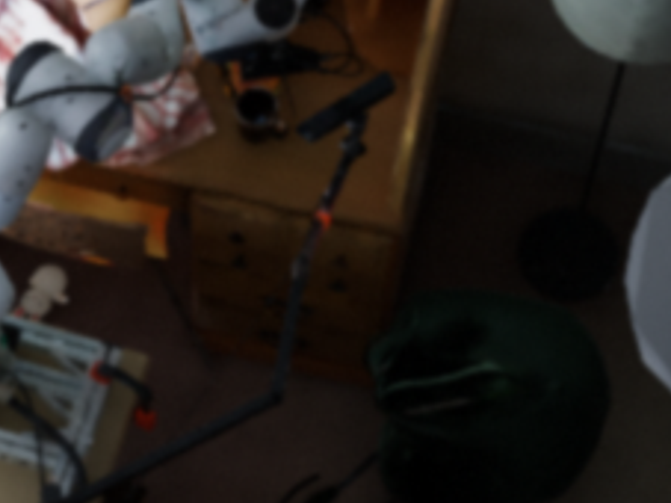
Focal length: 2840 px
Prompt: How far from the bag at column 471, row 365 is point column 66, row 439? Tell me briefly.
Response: ~0.85 meters

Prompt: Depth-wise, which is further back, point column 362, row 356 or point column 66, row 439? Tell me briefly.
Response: Looks like point column 362, row 356.

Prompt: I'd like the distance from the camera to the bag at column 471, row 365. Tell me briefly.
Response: Looks like 5.12 meters.

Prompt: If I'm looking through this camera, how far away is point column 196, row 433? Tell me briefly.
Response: Maybe 4.33 meters.

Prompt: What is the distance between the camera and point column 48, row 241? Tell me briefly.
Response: About 5.06 meters.

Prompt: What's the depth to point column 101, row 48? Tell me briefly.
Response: Close to 4.29 meters.

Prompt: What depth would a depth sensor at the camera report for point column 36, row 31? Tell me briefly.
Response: That's 4.96 meters.

